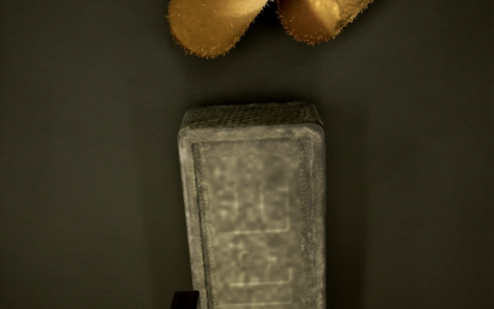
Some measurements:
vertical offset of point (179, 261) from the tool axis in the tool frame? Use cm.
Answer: 1.8 cm down
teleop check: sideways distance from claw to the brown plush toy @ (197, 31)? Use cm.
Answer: 4.5 cm left
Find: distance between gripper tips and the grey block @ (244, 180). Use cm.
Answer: 5.4 cm
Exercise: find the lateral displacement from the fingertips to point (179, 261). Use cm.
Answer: 5.8 cm left
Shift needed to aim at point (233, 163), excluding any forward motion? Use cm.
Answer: 3.3 cm left, 3.3 cm up
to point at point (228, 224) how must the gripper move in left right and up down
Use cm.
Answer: 3.5 cm left, 1.0 cm up
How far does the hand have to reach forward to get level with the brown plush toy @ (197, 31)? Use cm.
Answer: 2.6 cm
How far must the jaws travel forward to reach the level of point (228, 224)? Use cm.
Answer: 4.0 cm
